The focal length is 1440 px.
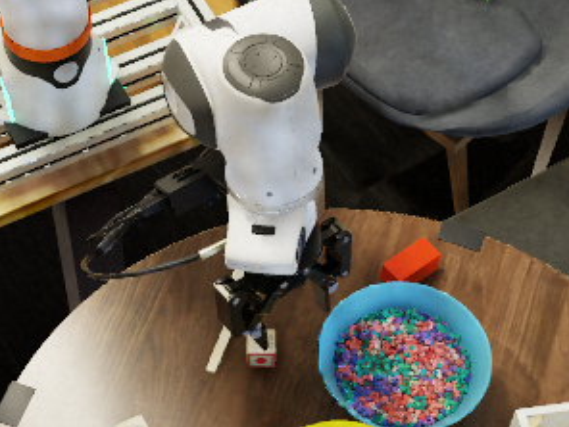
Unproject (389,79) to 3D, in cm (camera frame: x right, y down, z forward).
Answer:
(17.1, -22.0, 240.1)

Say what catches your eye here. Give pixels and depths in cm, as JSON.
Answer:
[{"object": "red rectangular block", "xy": [425, 254], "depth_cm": 158.8}]

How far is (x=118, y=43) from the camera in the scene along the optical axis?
2072 mm

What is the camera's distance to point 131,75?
2003mm

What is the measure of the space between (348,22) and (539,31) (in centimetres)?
127.2

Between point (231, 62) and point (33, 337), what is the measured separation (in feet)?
5.016

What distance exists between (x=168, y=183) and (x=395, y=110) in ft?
3.610

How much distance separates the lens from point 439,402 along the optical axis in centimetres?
146.8

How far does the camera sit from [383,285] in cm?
151.8

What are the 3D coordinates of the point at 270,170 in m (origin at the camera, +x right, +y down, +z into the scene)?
(-0.013, -0.037, 1.236)

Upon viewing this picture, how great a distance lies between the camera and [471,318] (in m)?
1.500

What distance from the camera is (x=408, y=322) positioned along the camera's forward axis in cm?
152.2

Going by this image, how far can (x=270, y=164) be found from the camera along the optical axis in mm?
1231

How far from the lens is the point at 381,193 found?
2853 millimetres

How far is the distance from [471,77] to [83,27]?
811 millimetres
